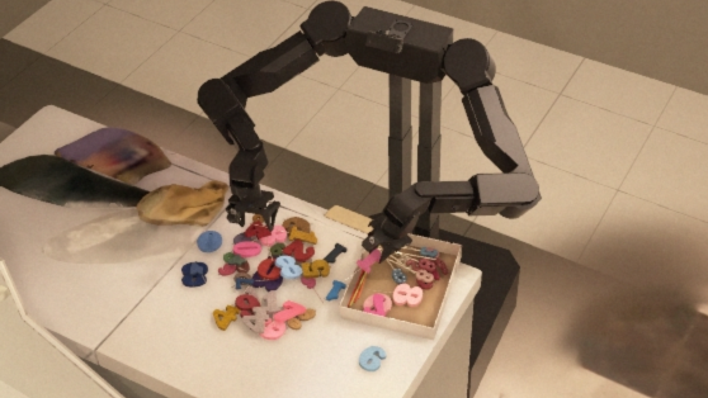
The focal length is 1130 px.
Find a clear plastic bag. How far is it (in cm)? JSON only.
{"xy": [93, 238], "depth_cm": 301.0}
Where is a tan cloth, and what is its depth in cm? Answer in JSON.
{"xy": [171, 202], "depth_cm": 306.8}
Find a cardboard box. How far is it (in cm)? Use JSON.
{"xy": [401, 320], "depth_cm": 284.1}
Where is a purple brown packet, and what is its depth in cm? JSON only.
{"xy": [97, 148], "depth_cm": 326.5}
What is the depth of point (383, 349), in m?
2.777
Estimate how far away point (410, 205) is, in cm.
274.5
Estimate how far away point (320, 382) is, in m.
2.705
